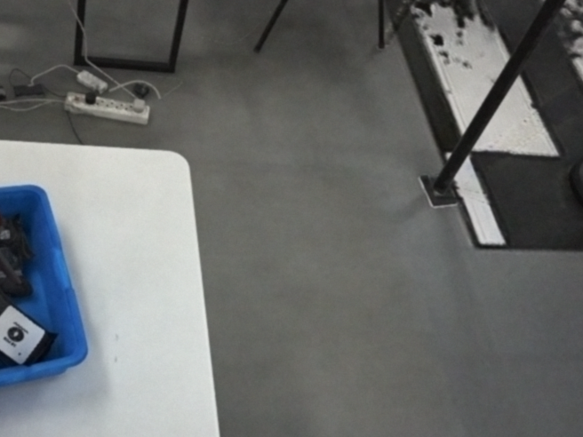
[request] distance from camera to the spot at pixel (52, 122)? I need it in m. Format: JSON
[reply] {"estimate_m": 2.41}
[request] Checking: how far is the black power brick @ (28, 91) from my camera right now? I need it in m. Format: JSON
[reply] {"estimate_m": 2.42}
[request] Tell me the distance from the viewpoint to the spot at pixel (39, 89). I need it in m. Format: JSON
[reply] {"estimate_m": 2.44}
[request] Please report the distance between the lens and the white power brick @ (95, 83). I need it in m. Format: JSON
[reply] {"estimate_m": 2.53}
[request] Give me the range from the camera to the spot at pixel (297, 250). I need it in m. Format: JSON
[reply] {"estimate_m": 2.35}
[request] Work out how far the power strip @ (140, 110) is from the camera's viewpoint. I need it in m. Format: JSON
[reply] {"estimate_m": 2.47}
